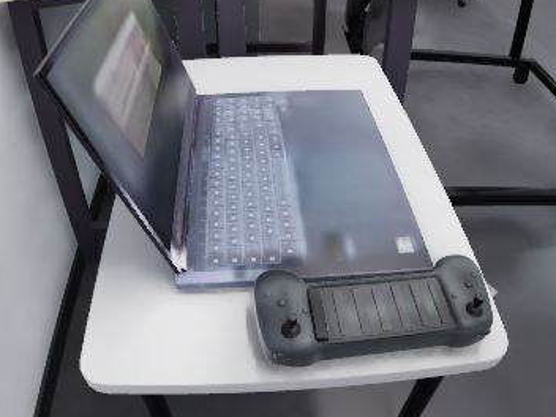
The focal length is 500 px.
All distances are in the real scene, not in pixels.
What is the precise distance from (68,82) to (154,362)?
0.796 ft

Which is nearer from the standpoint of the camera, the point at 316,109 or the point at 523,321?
the point at 316,109

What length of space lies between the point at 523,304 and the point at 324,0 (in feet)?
4.514

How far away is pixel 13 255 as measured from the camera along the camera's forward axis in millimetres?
898

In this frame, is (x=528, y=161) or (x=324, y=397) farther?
(x=528, y=161)

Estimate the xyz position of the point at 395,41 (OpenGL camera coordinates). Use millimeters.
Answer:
(231, 322, -919)

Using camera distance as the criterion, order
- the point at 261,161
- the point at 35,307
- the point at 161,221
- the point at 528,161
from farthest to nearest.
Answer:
the point at 528,161, the point at 35,307, the point at 261,161, the point at 161,221

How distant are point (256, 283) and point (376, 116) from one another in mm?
373

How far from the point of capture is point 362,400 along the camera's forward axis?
101.6cm

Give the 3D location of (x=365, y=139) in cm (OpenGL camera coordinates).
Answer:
(11.3, 8.9, -63.7)

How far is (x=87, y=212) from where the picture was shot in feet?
3.889

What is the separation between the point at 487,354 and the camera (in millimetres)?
416

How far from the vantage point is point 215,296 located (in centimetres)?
46.5

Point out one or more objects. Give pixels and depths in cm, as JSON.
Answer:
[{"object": "dark grey laptop", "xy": [109, 78], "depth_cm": 42.4}, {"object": "dark grey game controller", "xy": [285, 326], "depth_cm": 39.4}]

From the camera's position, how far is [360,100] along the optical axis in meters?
0.712

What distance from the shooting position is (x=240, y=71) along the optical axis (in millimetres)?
804

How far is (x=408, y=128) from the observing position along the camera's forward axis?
683 mm

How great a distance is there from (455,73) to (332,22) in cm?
76.2
